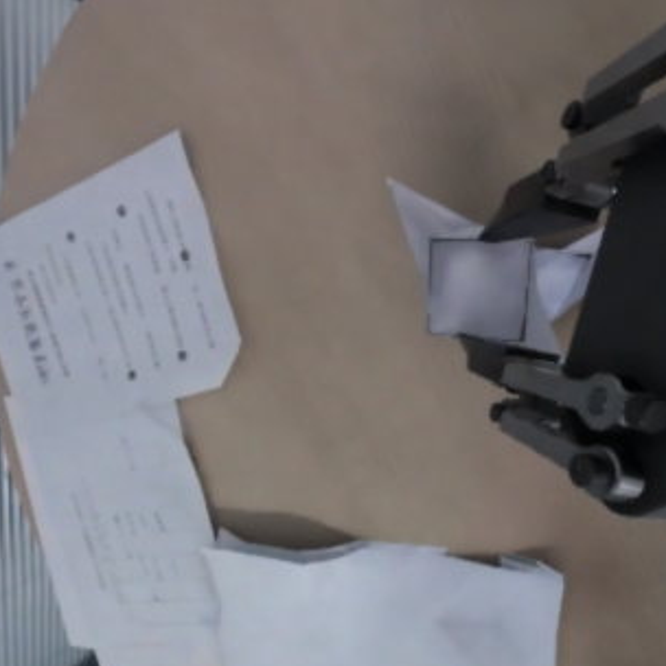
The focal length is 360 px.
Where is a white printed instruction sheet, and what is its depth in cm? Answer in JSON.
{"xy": [115, 323], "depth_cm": 33.6}
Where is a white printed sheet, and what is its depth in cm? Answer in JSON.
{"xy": [147, 566], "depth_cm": 36.9}
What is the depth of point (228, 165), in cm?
28.5
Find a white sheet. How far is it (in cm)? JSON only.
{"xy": [55, 566], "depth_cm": 40.7}
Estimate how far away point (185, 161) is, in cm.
29.0
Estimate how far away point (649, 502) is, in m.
0.063
